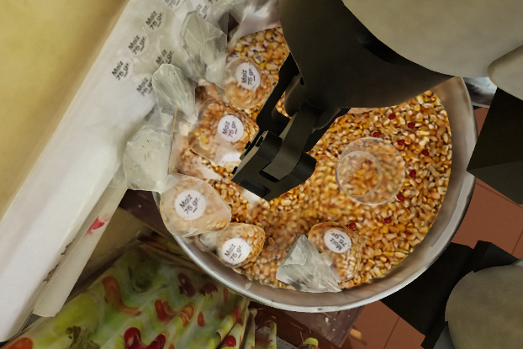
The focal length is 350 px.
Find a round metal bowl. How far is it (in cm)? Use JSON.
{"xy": [445, 220], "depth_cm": 39.9}
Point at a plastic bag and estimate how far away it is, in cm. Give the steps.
Location: (121, 148)
Endpoints: (118, 94), (187, 236)
Apparent size = sqrt((187 - 118)**2 + (236 - 94)**2) = 158 px
Real size ~ 15.1 cm
Distance = focal length * real size / apparent size = 350 * 15.1 / 158 = 33.4 cm
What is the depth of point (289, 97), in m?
0.150
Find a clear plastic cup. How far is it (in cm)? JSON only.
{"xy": [356, 154], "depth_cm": 44.3}
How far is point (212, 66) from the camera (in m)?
0.356
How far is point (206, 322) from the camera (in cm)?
80.5
